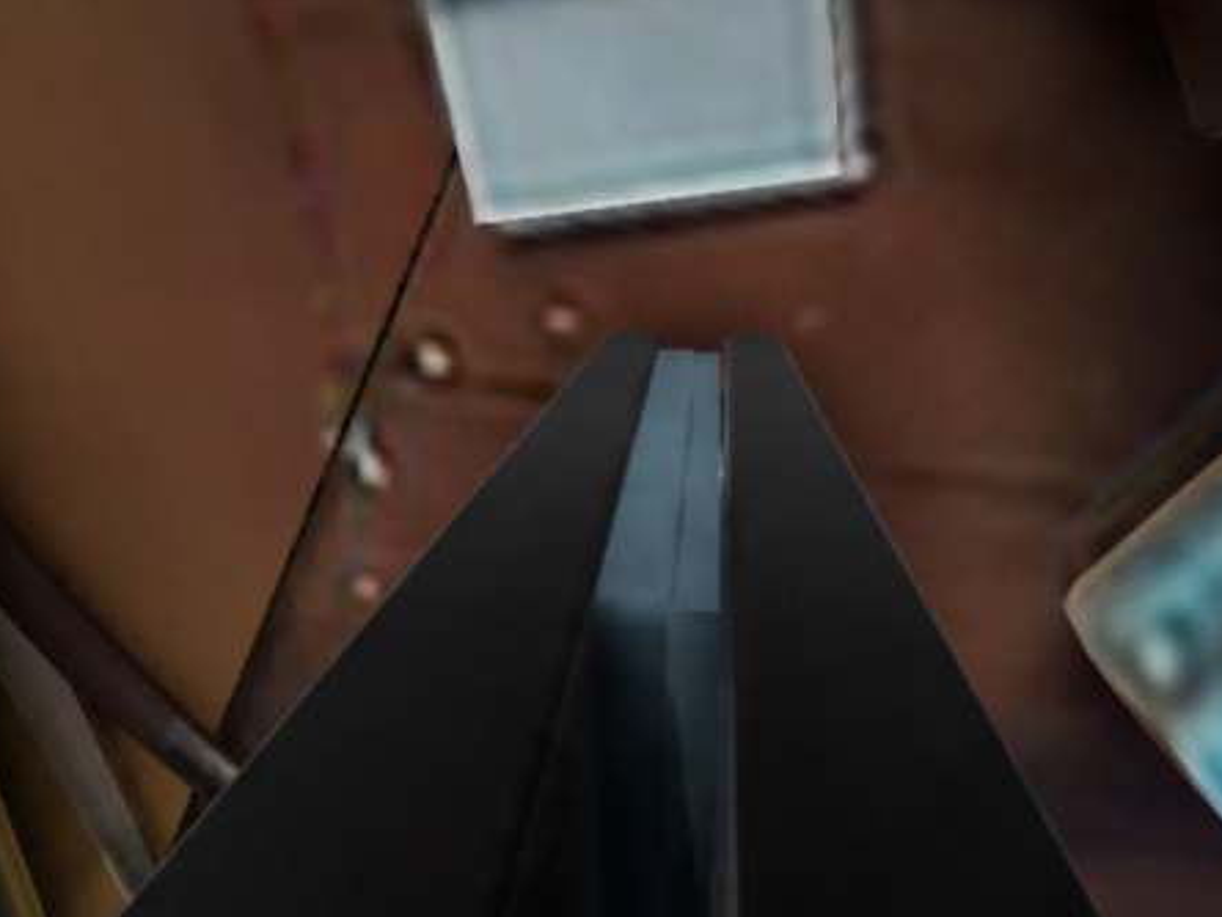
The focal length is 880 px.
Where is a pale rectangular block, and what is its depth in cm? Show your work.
Position in the image: (653, 26)
Edge pixels: (446, 94), (830, 39)
Size in pixels = sqrt((830 - 446)^2 + (94 - 39)^2) = 388 px
Real size: about 2.7 cm
Depth = focal length * real size / size in pixels = 880 * 2.7 / 388 = 6.1 cm
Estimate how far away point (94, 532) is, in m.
0.075
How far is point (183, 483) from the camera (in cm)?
7.3
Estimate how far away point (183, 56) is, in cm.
6.2
